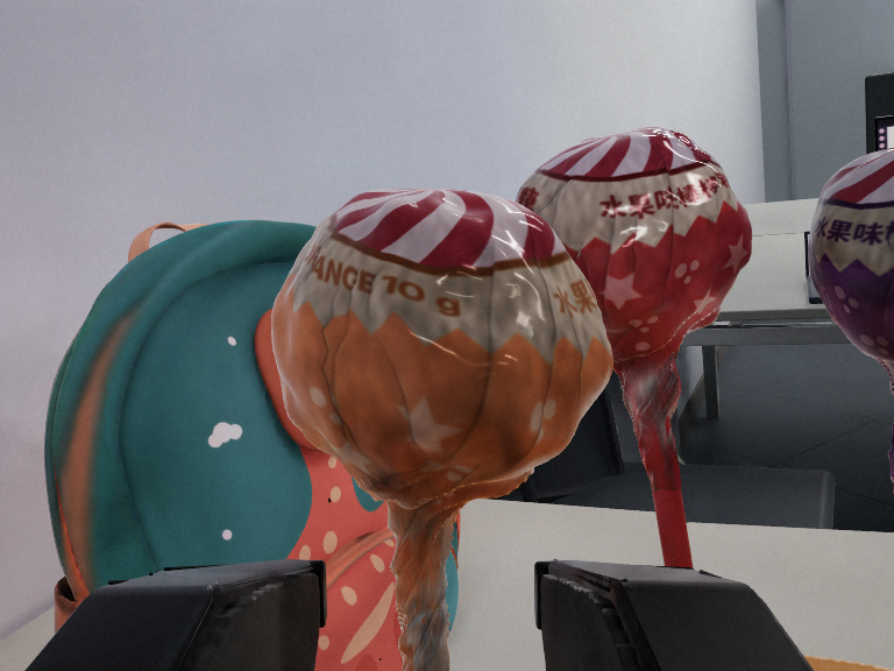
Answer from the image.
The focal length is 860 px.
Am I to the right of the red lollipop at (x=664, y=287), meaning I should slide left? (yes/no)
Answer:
No
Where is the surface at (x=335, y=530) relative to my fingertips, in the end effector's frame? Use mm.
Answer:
Left by 57 millimetres, down by 149 millimetres, forward by 356 millimetres
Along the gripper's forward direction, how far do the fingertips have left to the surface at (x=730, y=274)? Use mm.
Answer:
33 millimetres
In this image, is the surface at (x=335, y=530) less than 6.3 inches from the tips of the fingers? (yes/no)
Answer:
No
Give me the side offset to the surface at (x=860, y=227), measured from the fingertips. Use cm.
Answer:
Right by 4.5 centimetres
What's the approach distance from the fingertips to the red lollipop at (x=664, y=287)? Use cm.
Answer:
2.7 centimetres
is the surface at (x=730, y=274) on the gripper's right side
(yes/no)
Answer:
Yes
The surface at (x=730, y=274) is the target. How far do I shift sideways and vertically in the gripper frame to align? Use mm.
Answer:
Right by 35 millimetres, up by 24 millimetres
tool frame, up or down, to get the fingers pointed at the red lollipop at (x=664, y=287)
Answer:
Up
